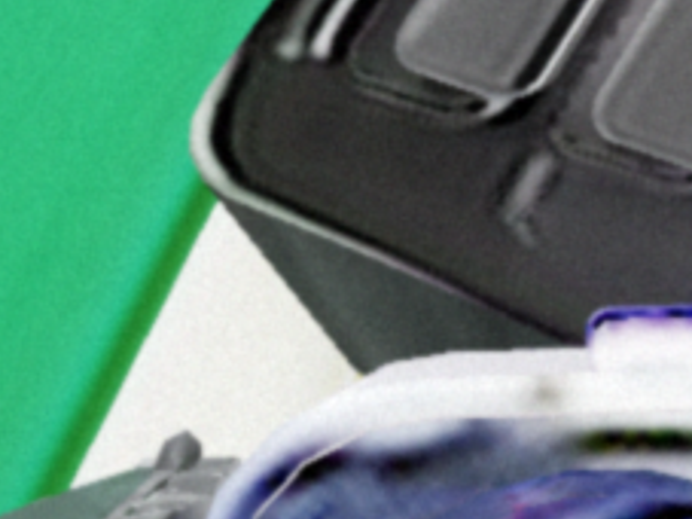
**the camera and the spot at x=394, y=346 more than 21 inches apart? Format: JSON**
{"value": false}

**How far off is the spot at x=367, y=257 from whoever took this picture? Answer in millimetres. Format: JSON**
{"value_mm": 284}

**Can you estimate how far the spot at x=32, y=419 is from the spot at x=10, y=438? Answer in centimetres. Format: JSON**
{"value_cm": 0.5}

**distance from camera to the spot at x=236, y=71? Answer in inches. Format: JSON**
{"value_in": 12.1}

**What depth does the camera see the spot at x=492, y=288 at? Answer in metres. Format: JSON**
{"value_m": 0.273}

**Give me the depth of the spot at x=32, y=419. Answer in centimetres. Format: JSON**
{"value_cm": 36.7}

